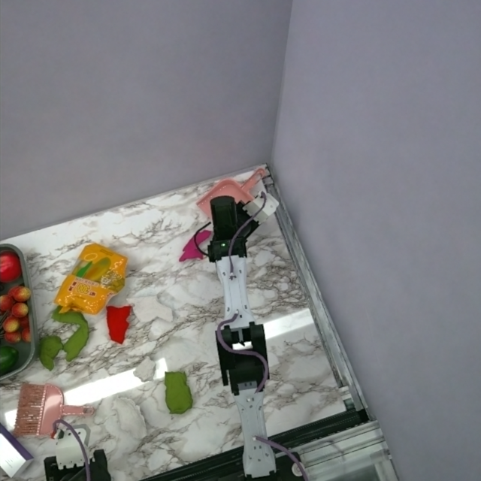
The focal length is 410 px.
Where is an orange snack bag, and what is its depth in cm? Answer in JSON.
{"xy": [98, 285], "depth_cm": 105.6}
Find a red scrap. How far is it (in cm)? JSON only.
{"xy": [114, 326], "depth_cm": 108.3}
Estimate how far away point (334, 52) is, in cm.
63.9
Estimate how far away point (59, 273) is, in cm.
114.5
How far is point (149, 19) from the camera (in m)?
0.690
